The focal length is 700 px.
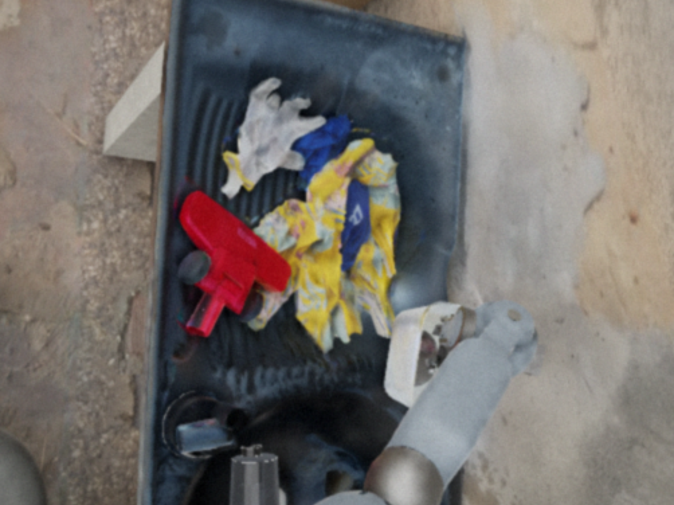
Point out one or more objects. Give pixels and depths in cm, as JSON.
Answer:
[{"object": "white work glove", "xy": [263, 136], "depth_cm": 111.7}, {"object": "red vacuum floor nozzle", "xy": [238, 246], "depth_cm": 105.3}, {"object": "black plastic fitting", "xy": [196, 417], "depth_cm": 96.7}, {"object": "yellow floral cloth", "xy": [309, 259], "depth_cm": 118.7}, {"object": "blue crumpled cloth", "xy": [314, 147], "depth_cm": 117.8}]

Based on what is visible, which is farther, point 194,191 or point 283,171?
point 283,171

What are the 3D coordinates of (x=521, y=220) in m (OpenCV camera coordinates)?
(0.286, -0.049, 1.068)

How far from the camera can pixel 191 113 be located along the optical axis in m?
1.030

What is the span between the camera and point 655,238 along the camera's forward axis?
844 millimetres

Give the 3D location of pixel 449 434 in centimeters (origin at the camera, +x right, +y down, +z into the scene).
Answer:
(10.9, 17.6, 67.6)

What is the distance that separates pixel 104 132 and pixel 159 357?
1.035 metres

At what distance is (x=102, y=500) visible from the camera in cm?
179.0

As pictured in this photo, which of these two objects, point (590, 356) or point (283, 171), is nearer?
point (590, 356)

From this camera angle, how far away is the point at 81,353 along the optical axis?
179.0 centimetres

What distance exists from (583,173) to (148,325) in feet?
2.115

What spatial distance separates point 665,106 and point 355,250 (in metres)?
0.582

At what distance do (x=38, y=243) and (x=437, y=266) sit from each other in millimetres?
1063

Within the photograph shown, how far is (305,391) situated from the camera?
1106 millimetres

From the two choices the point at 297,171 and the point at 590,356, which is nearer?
the point at 590,356

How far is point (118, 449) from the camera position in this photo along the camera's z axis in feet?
5.955

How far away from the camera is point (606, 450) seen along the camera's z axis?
898 mm

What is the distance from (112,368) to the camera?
5.973 feet
